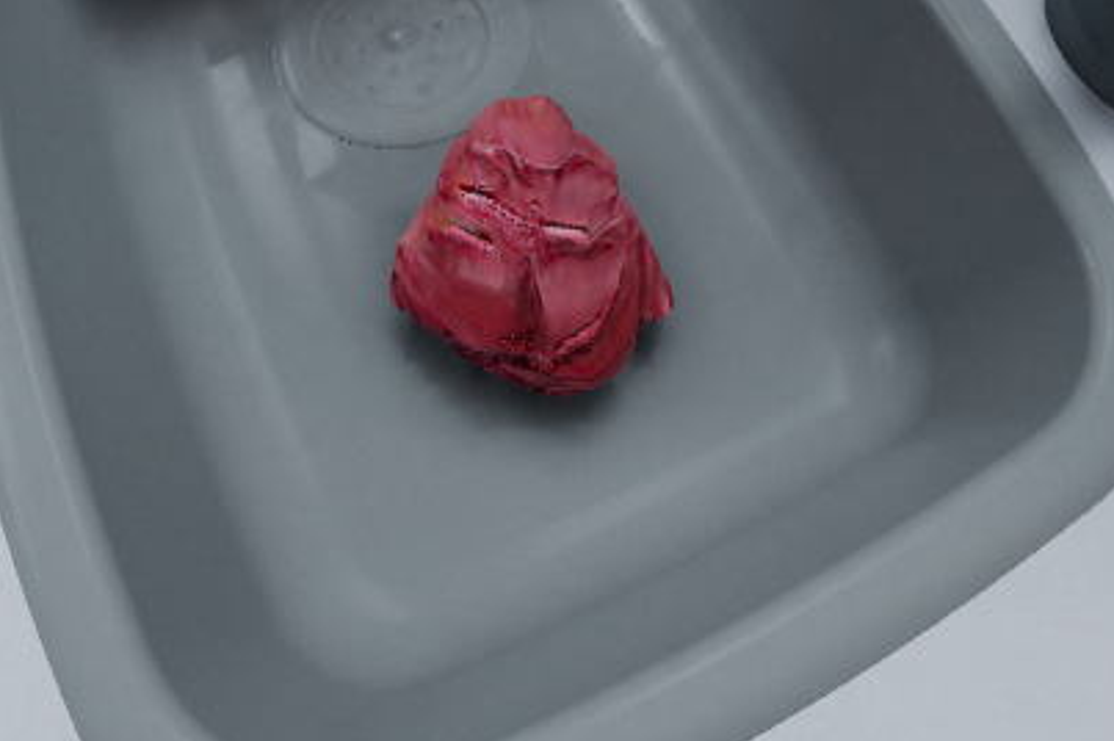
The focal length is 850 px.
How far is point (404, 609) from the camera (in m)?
0.15
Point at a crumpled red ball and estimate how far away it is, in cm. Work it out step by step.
Pixel: (532, 280)
Opposite edges: (439, 173), (635, 340)
Span in pixels = √((635 − 439)² + (340 − 173)²) = 257 px
Actual span ≈ 4.5 cm
Distance from the camera = focal length × actual span ÷ span in pixels = 850 × 4.5 ÷ 257 = 14.9 cm
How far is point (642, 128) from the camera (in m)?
0.19
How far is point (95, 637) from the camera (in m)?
0.09
